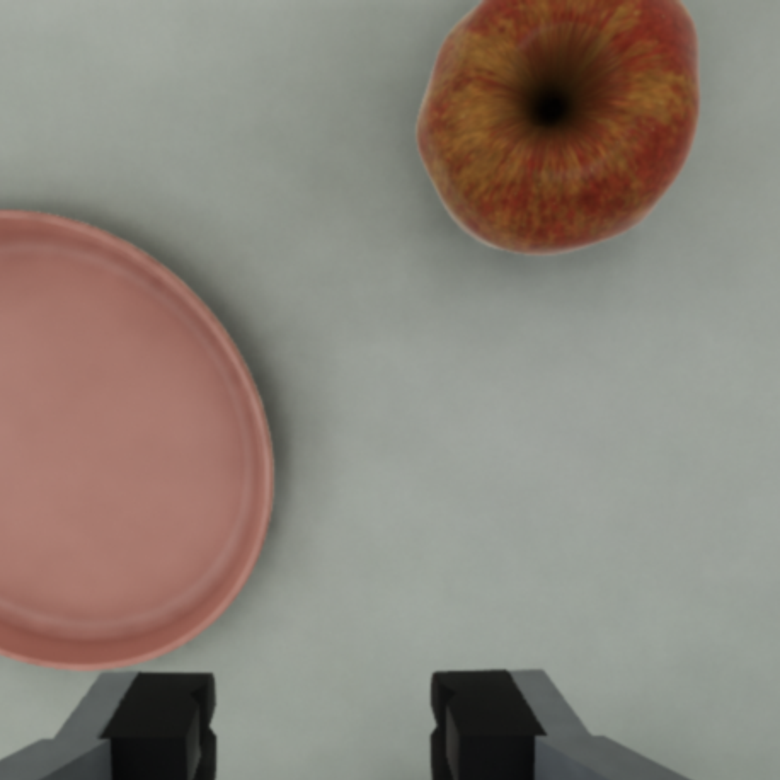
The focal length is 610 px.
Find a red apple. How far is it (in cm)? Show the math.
Pixel: (527, 133)
Opposite edges: (415, 127), (696, 127)
Span in pixels = 696 - 415 = 281 px
Actual span ≈ 7.0 cm
Distance = focal length × actual span / span in pixels = 610 × 7.0 / 281 = 15.2 cm
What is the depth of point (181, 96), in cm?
22.7
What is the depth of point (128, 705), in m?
0.07
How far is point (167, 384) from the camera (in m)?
0.25
